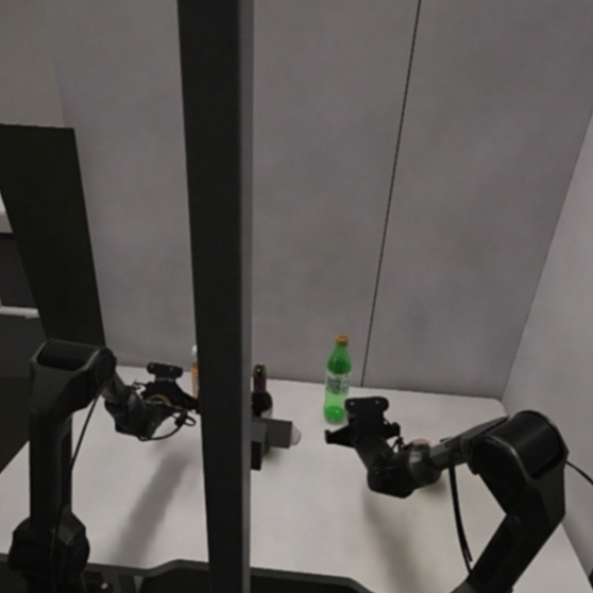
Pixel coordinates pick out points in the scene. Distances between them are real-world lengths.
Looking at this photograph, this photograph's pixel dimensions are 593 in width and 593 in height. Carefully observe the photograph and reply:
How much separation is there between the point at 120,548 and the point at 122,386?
1.099 ft

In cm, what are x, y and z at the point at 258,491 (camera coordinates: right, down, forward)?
(-8.1, 42.3, 99.9)

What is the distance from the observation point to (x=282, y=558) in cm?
86.3

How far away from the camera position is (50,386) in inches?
25.11

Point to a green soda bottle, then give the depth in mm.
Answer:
(332, 410), 1179 mm

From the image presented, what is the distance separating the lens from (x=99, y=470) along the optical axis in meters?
1.036

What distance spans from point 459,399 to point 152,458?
2.751 feet

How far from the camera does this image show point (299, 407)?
49.37 inches

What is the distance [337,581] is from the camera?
0.843m

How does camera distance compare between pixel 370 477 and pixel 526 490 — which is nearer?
pixel 526 490

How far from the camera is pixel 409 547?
89.1 centimetres

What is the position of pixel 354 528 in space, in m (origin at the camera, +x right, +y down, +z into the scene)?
(0.117, 0.468, 0.925)

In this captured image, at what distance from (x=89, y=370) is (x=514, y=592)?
821 mm

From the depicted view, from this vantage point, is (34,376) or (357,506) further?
(357,506)

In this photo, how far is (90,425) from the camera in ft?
3.811

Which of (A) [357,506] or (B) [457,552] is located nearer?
(B) [457,552]

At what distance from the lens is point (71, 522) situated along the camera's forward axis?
68.0 centimetres

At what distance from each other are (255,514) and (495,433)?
604 millimetres
